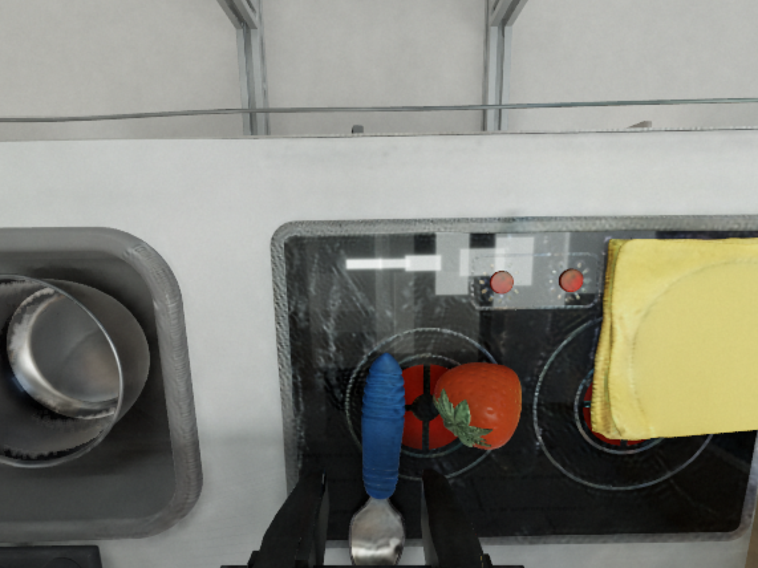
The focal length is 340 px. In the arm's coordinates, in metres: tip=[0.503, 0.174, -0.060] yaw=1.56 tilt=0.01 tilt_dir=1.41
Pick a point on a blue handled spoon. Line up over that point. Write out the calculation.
Blue handled spoon: pixel (380, 458)
Spot straight below the gripper: (373, 454)
Error right in the image ≈ 0.004 m
Error up in the image ≈ -0.002 m
Image right, in the arm's axes = (cos(yaw), sin(yaw)) = (cos(1.56), sin(1.56)) = (0.011, 1.000)
Image up, in the arm's axes = (-sin(yaw), cos(yaw)) = (-1.000, 0.011)
Move = error right * image right + error up * image up = 0.004 * (0.011, 1.000) + (-0.002) * (-1.000, 0.011) = (0.002, 0.004) m
Target = tip + move = (0.503, 0.174) + (0.002, 0.004) = (0.505, 0.178) m
Length of the move = sqrt(0.002^2 + 0.004^2) = 0.004 m
Already lined up (within 0.02 m)? 0.004 < 0.02, so yes
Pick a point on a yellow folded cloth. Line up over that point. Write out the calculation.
Yellow folded cloth: pixel (694, 355)
Spot straight below the gripper: (373, 454)
Error right in the image ≈ 0.170 m
Error up in the image ≈ 0.050 m
Image right, in the arm's axes = (cos(yaw), sin(yaw)) = (cos(1.56), sin(1.56)) = (0.011, 1.000)
Image up, in the arm's axes = (-sin(yaw), cos(yaw)) = (-1.000, 0.011)
Move = error right * image right + error up * image up = 0.170 * (0.011, 1.000) + 0.050 * (-1.000, 0.011) = (-0.048, 0.171) m
Target = tip + move = (0.503, 0.174) + (-0.048, 0.171) = (0.455, 0.345) m
Length of the move = sqrt((-0.048)^2 + 0.171^2) = 0.178 m
Already lined up (within 0.02 m)? 0.178 >= 0.02, so no
